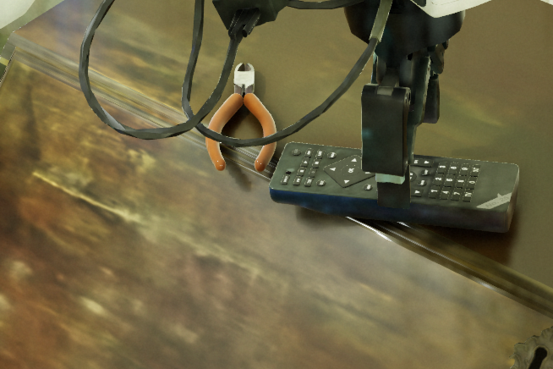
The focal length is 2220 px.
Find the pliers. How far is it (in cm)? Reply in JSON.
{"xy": [227, 109], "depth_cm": 155.4}
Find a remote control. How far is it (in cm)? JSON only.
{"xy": [331, 181], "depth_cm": 146.7}
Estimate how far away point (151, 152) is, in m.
1.566
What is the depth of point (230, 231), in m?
1.520
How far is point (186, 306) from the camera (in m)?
1.524
